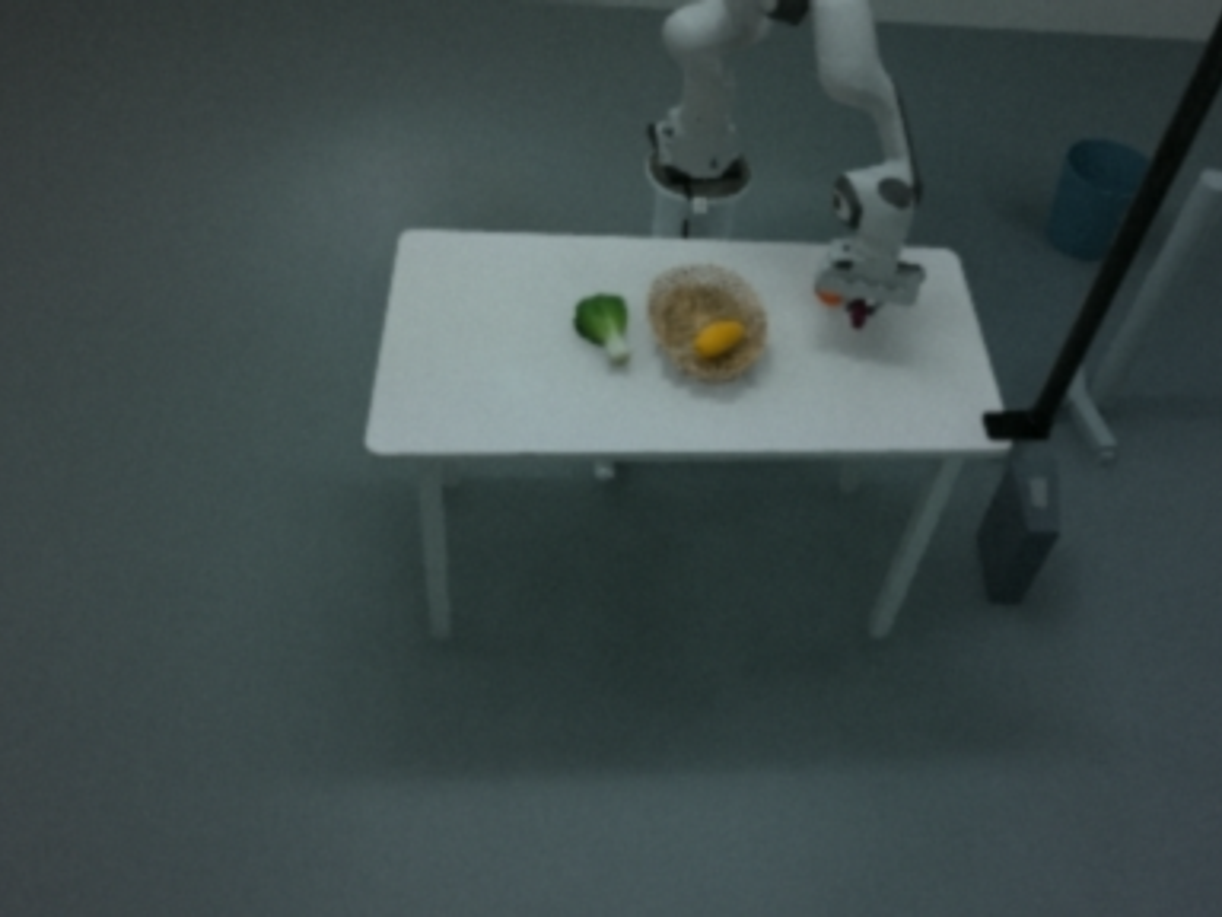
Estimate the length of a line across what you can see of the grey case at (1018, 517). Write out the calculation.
Actual size ≈ 35.6 cm
Edges: (1018, 462), (1018, 604)
Size in the image = 604 − 462 = 142 px
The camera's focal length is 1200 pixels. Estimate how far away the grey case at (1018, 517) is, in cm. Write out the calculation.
Depth = focal length × actual size / size in the image = 1200 × 35.6 / 142 = 300.8 cm
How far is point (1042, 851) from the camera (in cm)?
254.5
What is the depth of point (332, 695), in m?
2.617
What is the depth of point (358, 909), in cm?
232.7
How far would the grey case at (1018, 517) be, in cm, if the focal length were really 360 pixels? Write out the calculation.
Depth = focal length × actual size / size in the image = 360 × 35.6 / 142 = 90.3 cm
